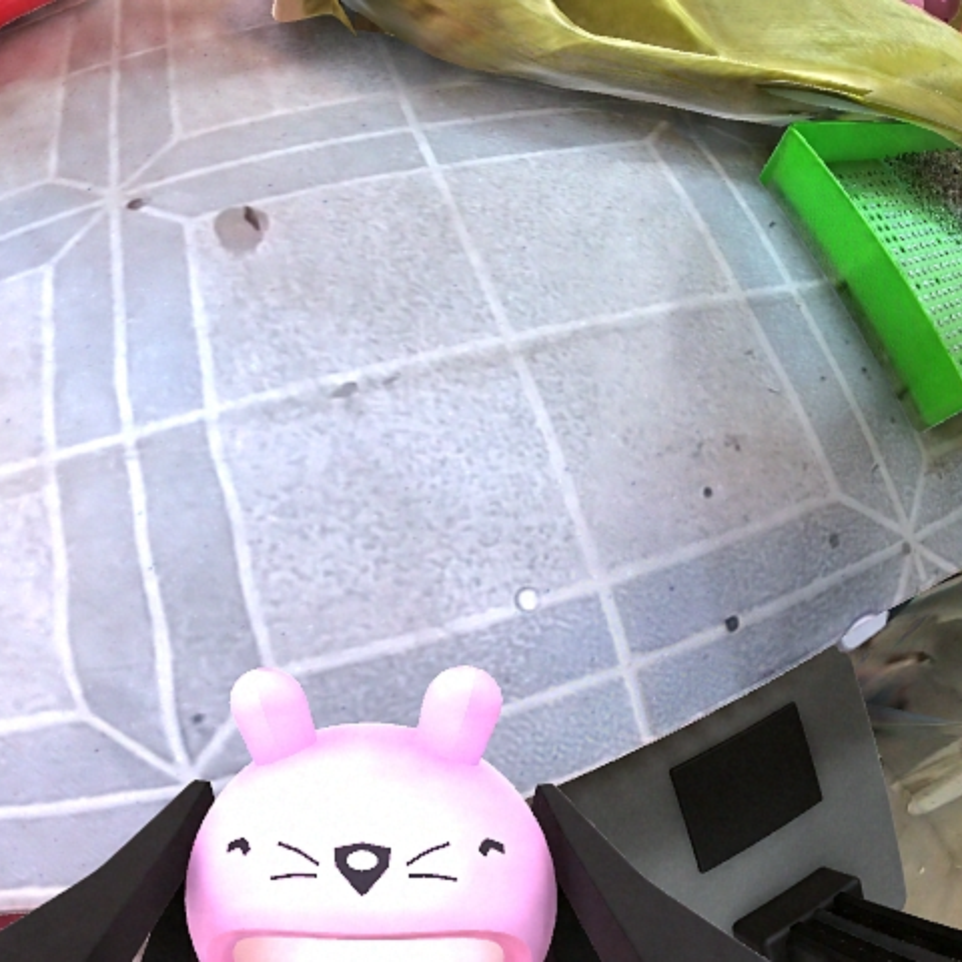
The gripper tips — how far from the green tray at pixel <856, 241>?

My estimate: 0.280 m.

